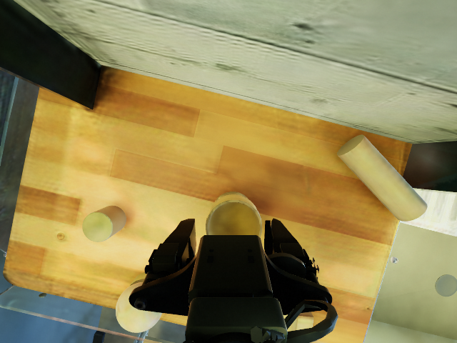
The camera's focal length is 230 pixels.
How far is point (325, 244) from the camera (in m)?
0.247
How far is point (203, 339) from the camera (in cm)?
6.7
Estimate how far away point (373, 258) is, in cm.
24.8
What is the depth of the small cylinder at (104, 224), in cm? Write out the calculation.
Actual span ≈ 2.7 cm
Edge pixels: (97, 210), (110, 236)
Span in the image = √((110 − 97)² + (236 − 210)²) = 29 px
Distance = focal length × actual span ÷ span in the image = 230 × 2.7 ÷ 29 = 21.4 cm
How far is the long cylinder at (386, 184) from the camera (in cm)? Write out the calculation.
Actual span ≈ 9.4 cm
Edge pixels: (347, 142), (417, 217)
Span in the image = √((417 − 347)² + (217 − 142)²) = 103 px
Distance = focal length × actual span ÷ span in the image = 230 × 9.4 ÷ 103 = 21.0 cm
